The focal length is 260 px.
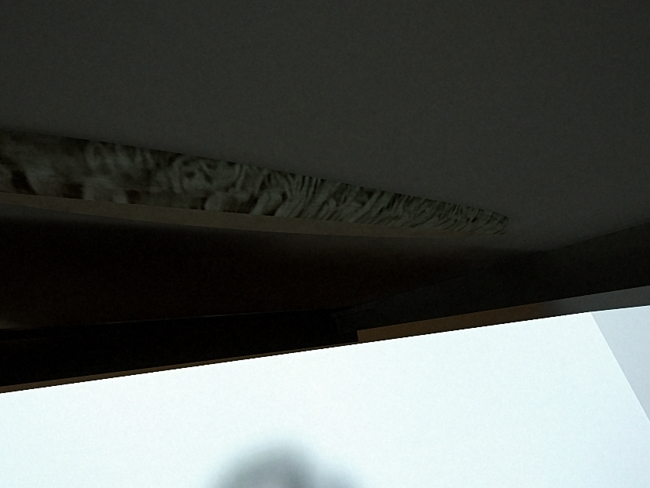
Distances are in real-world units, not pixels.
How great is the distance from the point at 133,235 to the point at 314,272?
25.6 centimetres

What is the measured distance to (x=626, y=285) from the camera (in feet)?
1.39

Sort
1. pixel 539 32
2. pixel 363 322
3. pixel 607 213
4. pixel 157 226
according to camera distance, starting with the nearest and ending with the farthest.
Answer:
pixel 539 32
pixel 157 226
pixel 607 213
pixel 363 322

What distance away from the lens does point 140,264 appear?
0.846 feet

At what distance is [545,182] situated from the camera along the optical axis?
23.1 cm

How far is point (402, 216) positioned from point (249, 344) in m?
0.85

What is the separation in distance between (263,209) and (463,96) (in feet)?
0.40

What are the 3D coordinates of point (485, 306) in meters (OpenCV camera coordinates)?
(0.326, 0.128, 0.590)

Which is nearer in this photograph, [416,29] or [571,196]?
[416,29]

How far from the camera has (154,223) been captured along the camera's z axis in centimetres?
18.2

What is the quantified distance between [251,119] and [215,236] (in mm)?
139

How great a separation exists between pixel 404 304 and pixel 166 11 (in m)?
0.80

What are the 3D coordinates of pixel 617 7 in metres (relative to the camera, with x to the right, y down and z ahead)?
(0.103, -0.085, 0.101)

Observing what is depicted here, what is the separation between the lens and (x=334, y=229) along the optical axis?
22.6 cm

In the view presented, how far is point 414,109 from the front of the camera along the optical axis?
0.416ft

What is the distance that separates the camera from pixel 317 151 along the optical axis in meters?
0.14

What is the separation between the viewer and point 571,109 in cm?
15.0

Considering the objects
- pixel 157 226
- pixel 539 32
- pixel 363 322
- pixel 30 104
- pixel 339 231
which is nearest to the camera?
pixel 30 104

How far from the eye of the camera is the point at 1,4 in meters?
0.06

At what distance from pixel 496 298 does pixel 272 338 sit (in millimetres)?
709

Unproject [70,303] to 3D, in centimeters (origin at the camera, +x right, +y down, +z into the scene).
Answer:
(-40.8, 9.4, 36.3)

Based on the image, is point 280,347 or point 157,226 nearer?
point 157,226

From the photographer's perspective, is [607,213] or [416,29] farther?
[607,213]
